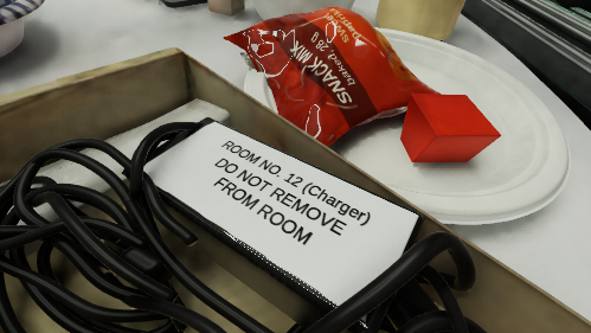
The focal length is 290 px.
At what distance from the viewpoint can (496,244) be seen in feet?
0.466

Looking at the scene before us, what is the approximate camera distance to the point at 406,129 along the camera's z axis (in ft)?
0.593

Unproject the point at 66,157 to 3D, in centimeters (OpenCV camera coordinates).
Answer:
(-8.7, -0.4, 11.6)

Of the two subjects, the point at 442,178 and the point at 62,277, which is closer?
the point at 62,277

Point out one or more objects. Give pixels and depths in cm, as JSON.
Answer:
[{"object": "red chips bag", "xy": [309, 88], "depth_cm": 17.8}, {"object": "red block", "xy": [443, 134], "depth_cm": 14.8}, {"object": "coiled black cable", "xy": [154, 257], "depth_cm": 9.7}]

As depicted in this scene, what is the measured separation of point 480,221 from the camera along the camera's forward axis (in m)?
0.131

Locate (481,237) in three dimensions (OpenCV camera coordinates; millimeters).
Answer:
(97, 37, 144)

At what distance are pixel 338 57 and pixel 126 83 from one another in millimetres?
123

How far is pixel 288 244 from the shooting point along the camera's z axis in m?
0.093

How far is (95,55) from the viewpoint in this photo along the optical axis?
0.246 metres

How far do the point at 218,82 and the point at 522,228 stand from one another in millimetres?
184

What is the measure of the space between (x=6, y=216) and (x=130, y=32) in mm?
230

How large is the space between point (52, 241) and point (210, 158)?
57 millimetres

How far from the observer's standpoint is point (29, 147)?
140 millimetres

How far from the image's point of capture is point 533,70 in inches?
11.08

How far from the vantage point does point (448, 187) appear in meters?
0.164

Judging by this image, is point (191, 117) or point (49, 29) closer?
point (191, 117)

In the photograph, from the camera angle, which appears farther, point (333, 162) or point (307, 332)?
point (333, 162)
